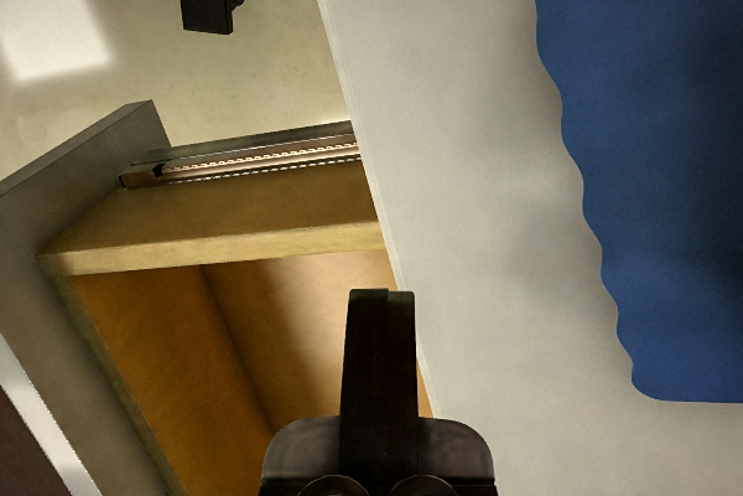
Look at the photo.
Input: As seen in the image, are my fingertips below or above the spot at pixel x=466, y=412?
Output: above
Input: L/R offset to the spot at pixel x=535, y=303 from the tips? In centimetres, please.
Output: 3.7 centimeters right
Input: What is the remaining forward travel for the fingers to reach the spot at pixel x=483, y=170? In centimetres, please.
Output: ~3.5 centimeters
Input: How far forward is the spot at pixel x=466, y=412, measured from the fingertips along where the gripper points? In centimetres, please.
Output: ~1.7 centimeters
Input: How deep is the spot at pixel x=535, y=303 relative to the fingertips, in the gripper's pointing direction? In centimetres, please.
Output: ~2.3 centimeters
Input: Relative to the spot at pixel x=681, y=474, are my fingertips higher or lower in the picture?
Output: higher
